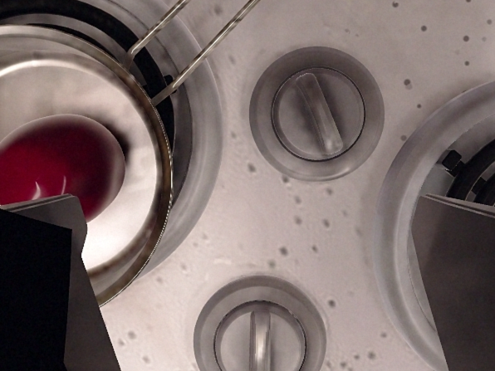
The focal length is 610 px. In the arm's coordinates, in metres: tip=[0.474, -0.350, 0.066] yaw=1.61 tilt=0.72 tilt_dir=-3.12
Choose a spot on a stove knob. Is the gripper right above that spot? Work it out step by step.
Stove knob: at (335, 106)
Going straight down, the gripper lands at: (252, 176)
Offset right in the image ~ 0.031 m
Offset up in the image ~ 0.028 m
Image right, in the arm's axes = (cos(yaw), sin(yaw)) = (cos(1.61), sin(1.61)) = (-0.039, 0.999)
Image up, in the arm's axes = (-sin(yaw), cos(yaw)) = (-0.999, -0.039)
Move = offset right * image right + offset up * image up = 0.031 * (-0.039, 0.999) + 0.028 * (-0.999, -0.039) = (-0.029, 0.030) m
New position = tip + move = (0.474, -0.350) + (-0.029, 0.030) = (0.445, -0.320) m
Distance to move = sqrt((-0.029)**2 + 0.030**2) = 0.042 m
Lined up (within 0.02 m)? 0.042 >= 0.02, so no
